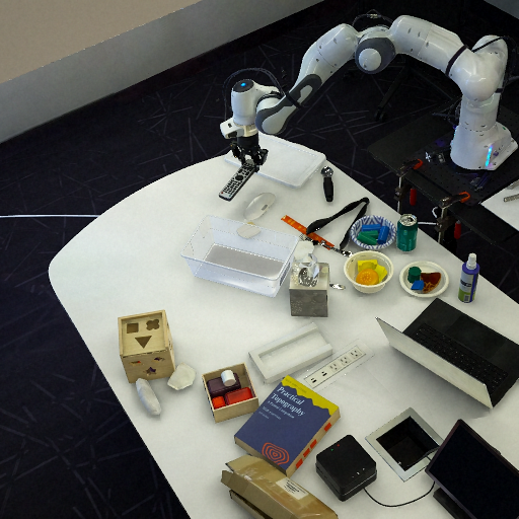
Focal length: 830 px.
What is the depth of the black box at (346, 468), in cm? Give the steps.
True size ≈ 13.2 cm
Edges: (331, 446), (361, 489)
Size in the image = √((361 - 331)² + (489 - 446)²) = 52 px
Distance = focal length · true size / size in the image = 830 · 13.2 / 52 = 210.7 cm
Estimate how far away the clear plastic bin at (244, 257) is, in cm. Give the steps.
True size ≈ 21.2 cm
Edges: (229, 285), (246, 223)
Size in the image = √((246 - 229)² + (285 - 223)²) = 64 px
Distance = focal length · true size / size in the image = 830 · 21.2 / 64 = 274.9 cm
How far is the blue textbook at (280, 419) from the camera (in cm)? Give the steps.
True size ≈ 19.1 cm
Edges: (261, 404), (314, 448)
Size in the image = √((314 - 261)² + (448 - 404)²) = 69 px
Distance = focal length · true size / size in the image = 830 · 19.1 / 69 = 229.8 cm
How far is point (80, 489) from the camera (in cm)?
304.9
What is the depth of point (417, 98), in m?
4.482
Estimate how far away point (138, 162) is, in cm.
430.0
